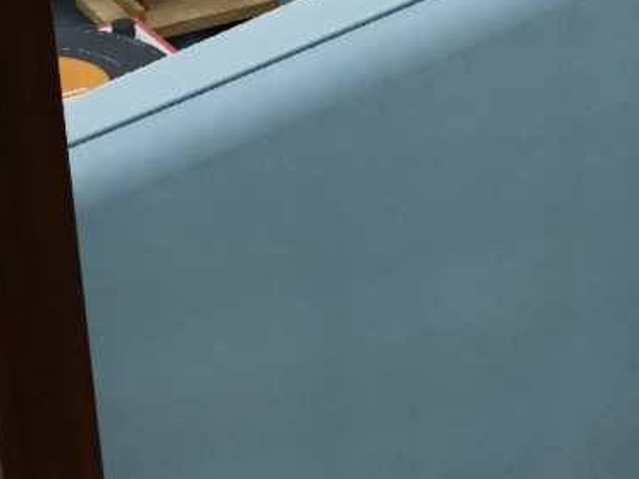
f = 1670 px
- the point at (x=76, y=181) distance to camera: 73 cm
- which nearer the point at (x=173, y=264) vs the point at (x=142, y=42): the point at (x=173, y=264)
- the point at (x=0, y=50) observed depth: 39 cm
